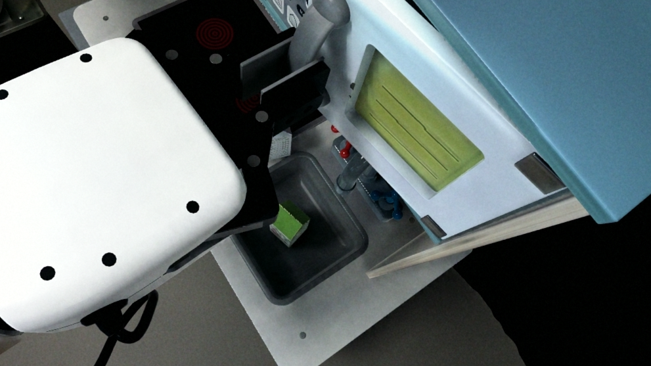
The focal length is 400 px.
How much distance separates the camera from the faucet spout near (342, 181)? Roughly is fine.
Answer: Estimated at 16 inches.
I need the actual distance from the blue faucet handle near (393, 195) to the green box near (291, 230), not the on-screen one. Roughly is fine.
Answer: About 5 inches.
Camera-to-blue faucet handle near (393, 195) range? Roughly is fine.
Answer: Maybe 19 inches.
